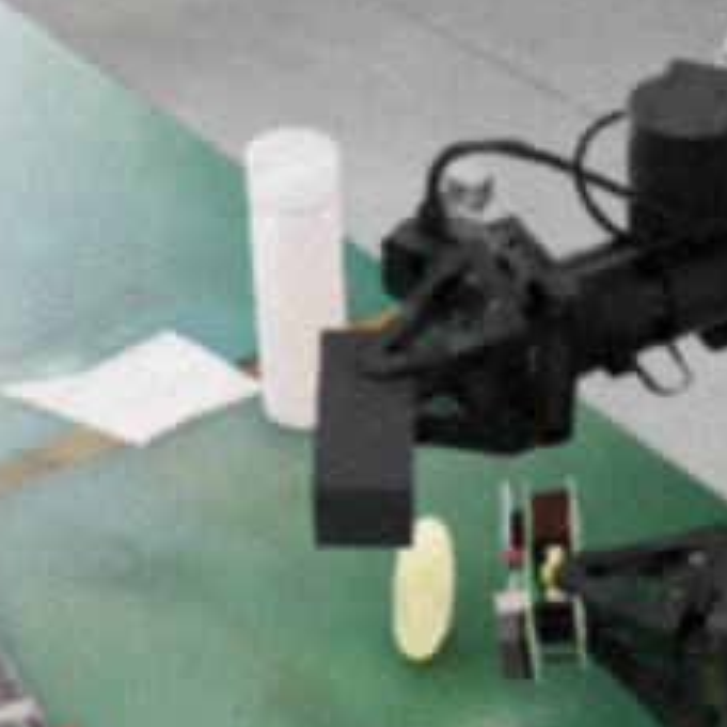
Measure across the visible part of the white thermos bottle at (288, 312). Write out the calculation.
Real span ~ 6.2 cm
Endpoints: (256, 315), (345, 309)
Apparent span = sqrt((345 - 256)**2 + (315 - 309)**2) = 89 px
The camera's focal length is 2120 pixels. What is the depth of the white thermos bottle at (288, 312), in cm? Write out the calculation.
Depth = focal length * real span / apparent span = 2120 * 6.2 / 89 = 147.7 cm
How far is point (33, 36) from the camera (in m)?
2.08
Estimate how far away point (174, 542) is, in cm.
142.0
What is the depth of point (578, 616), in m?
0.94
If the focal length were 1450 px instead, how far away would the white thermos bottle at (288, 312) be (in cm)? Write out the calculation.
Depth = focal length * real span / apparent span = 1450 * 6.2 / 89 = 101.0 cm
